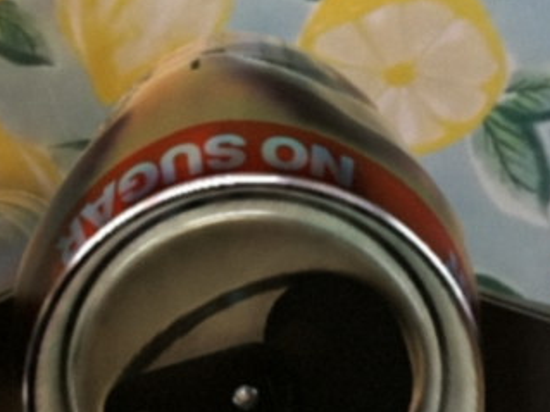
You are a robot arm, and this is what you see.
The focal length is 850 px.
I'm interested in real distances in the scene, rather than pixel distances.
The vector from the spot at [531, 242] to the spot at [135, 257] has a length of 26 cm.
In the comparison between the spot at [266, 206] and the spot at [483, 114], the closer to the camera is the spot at [266, 206].
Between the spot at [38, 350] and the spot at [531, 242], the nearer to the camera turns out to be the spot at [38, 350].
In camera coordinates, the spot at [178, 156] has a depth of 10 cm.
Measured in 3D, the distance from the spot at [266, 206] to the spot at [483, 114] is 24 cm.
